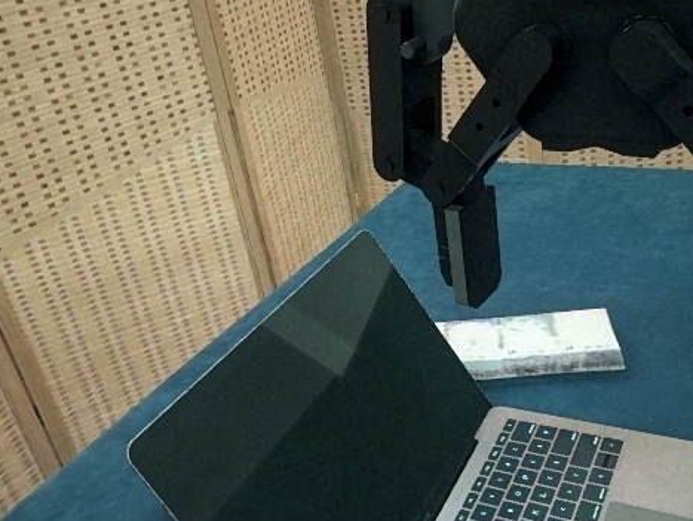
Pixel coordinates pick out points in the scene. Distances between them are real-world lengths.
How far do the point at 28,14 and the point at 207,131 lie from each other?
0.35m

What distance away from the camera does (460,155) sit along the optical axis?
0.23 metres

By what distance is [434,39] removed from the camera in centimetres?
22.2

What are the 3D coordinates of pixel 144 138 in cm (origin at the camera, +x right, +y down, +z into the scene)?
(-33.2, -20.1, 126.2)

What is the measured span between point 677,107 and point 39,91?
3.628 feet

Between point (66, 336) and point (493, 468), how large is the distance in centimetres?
84.2

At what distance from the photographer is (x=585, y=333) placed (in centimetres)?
74.0

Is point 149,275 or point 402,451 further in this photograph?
point 149,275

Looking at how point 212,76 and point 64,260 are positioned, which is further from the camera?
point 212,76

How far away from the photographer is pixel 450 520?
22.62 inches

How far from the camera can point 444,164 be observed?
231 millimetres

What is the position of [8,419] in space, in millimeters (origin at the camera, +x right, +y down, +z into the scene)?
(-523, 246, 1183)

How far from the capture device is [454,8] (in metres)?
0.21

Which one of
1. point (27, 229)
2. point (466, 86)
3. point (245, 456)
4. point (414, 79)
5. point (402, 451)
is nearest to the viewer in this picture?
point (414, 79)

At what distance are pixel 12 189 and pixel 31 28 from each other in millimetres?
231

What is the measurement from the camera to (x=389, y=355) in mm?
621

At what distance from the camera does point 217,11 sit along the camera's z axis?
4.330ft
